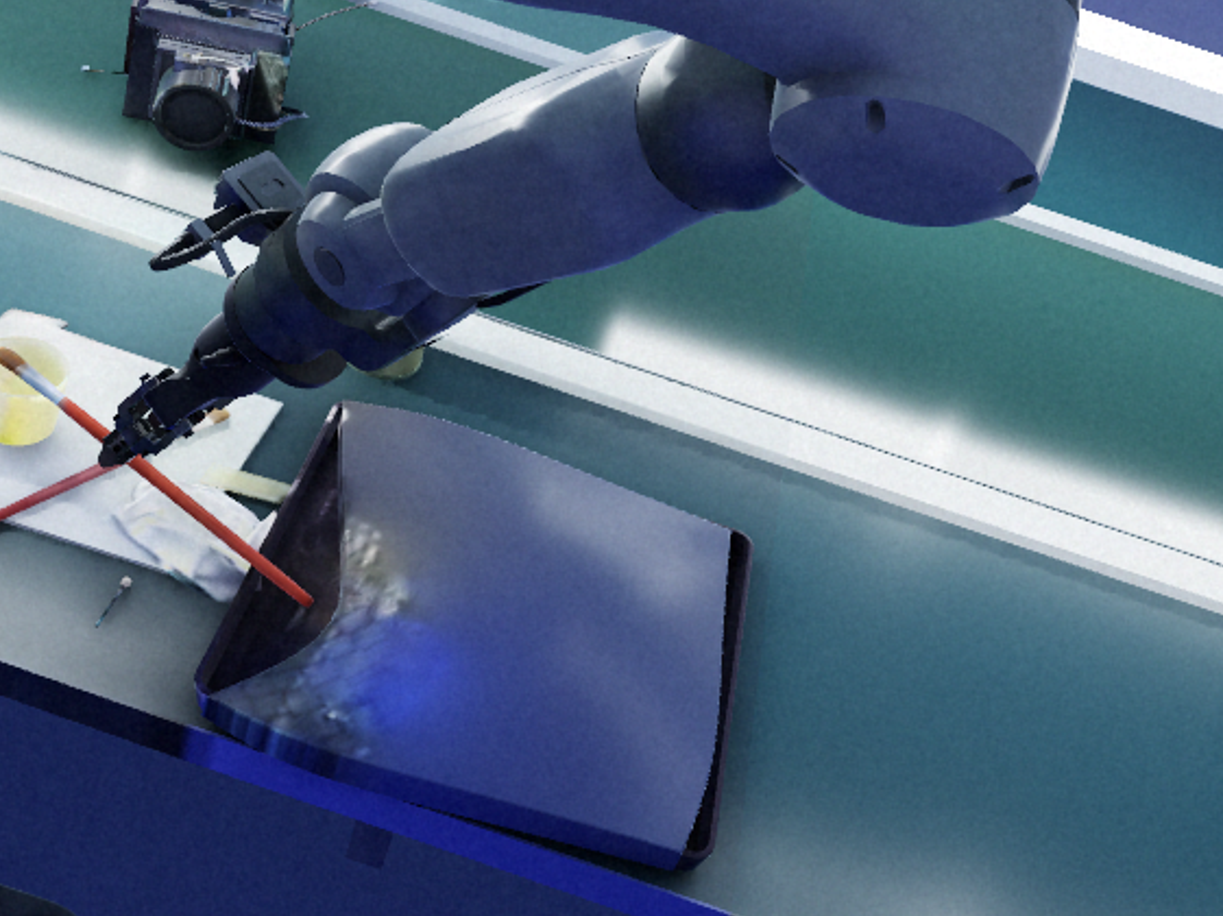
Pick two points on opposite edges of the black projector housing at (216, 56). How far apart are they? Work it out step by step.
Physical span ≈ 14.8 cm
Endpoints: (126, 41), (289, 68)
Span in the image = √((289 − 126)² + (68 − 41)²) = 165 px
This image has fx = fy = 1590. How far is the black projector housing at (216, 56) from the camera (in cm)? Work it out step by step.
Depth = focal length × physical span / span in the image = 1590 × 14.8 / 165 = 142.6 cm
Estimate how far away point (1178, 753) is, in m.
1.124
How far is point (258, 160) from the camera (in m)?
0.864
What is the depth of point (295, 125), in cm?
147.1
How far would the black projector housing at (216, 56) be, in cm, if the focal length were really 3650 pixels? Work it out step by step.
Depth = focal length × physical span / span in the image = 3650 × 14.8 / 165 = 327.4 cm
